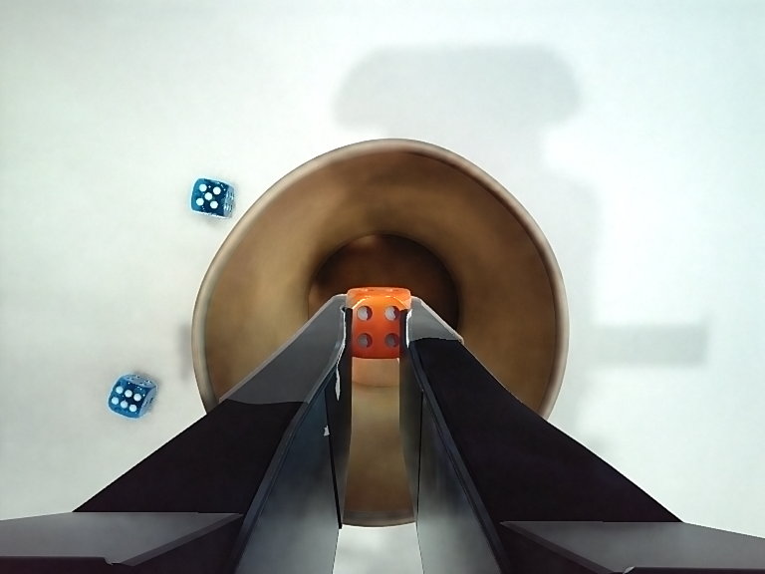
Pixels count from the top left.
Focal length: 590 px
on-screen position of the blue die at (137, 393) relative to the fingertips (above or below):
below
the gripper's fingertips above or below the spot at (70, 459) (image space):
above
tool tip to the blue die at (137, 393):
12.5cm
